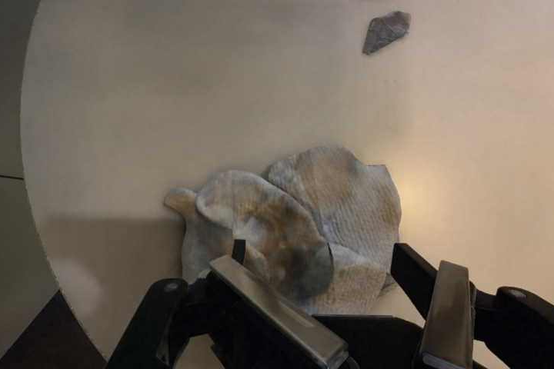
How big is the gap between the gripper tips and the small grey scrap? [cm] Round it. Answer: That's about 29 centimetres.
In this picture, pixel column 455, row 127 is left of the gripper or right? Answer: For pixel column 455, row 127, it's right.
Could you tell me the side and height adjustment to line the gripper up with pixel column 381, row 134? [cm] Round it. Answer: Just 10 centimetres right and 7 centimetres up.
How far ahead along the tool axis is pixel column 381, row 134 from the TCP? [cm] Round it. Answer: Roughly 14 centimetres ahead of the tips.
With respect to the gripper, is pixel column 382, row 24 located on the left or on the right? Answer: Pretty sure it's right.
